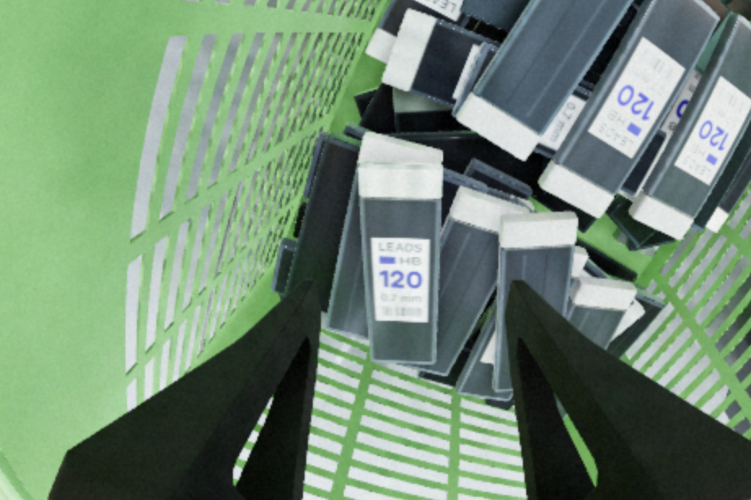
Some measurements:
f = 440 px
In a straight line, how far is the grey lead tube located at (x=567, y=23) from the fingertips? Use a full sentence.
Distance from the claw tips to the grey lead tube located at (x=567, y=23) is estimated at 109 mm.
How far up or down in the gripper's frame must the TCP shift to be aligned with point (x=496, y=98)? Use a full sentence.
The up/down move of the end effector in its own frame that lines it up with point (x=496, y=98) is 29 mm up.
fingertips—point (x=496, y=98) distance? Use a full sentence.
Point (x=496, y=98) is located 82 mm from the end effector's fingertips.
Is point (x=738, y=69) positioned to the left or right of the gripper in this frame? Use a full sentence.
Relative to my fingers, point (x=738, y=69) is on my right.
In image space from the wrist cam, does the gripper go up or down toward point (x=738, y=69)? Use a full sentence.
In image space, the end effector points at point (x=738, y=69) after moving up.
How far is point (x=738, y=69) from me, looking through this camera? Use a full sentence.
Measured from the camera, point (x=738, y=69) is 147 mm away.
